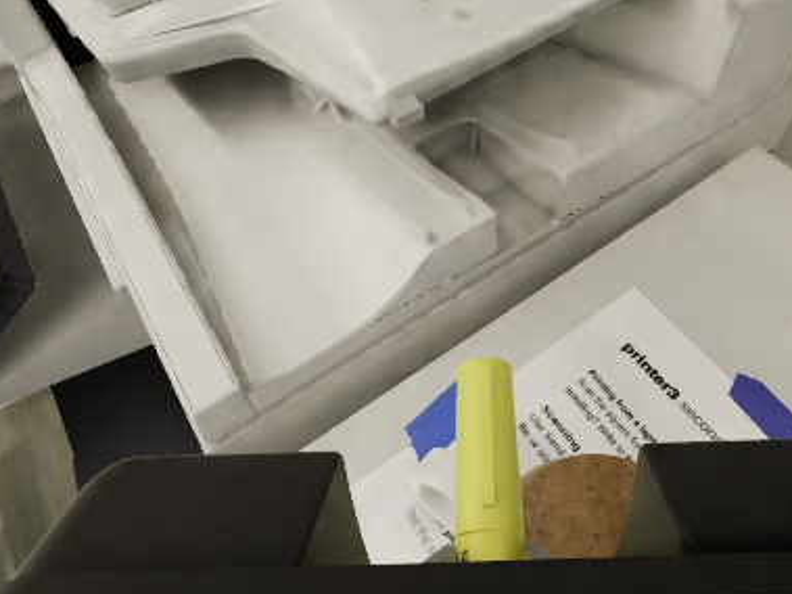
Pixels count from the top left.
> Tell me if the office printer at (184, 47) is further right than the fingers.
No
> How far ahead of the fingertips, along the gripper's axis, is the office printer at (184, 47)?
273 millimetres
